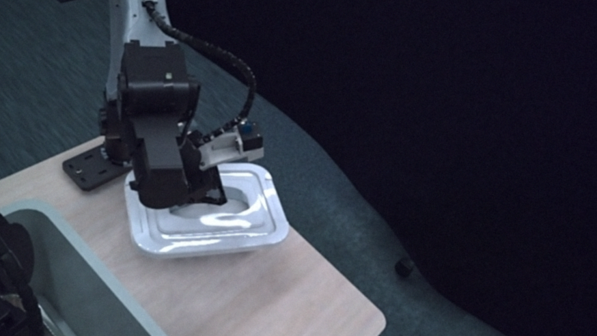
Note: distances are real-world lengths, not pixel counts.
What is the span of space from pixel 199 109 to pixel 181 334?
1.293 meters

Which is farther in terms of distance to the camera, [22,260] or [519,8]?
[519,8]

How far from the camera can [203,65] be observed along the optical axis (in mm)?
2131

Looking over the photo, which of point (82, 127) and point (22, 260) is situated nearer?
point (22, 260)

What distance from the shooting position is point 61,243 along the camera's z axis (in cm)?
63.2

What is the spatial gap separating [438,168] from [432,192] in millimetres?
84

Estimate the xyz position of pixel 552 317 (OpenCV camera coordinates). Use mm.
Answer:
(745, 438, 1546)

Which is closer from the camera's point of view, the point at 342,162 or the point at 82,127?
the point at 82,127

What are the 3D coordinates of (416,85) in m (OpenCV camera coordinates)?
(0.349, -0.246, 1.569)

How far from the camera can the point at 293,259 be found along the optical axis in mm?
911

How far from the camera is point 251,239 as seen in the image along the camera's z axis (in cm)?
79.2

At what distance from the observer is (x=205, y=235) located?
0.780 m

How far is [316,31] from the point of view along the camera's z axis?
70.74 inches

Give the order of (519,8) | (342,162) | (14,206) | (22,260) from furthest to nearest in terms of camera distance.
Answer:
1. (342,162)
2. (519,8)
3. (14,206)
4. (22,260)

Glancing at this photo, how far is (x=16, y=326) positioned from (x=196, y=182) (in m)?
0.281

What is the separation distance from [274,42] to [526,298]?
1.197m

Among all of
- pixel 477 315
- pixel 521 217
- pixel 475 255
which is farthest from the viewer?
pixel 477 315

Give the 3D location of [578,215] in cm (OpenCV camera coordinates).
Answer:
(69.9, 11.9, 131.9)

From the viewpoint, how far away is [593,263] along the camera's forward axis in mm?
1386

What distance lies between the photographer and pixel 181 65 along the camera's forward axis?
59.9 cm

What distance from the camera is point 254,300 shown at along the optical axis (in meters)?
0.838

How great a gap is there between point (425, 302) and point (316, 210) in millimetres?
465

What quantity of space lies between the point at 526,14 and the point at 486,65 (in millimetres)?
163
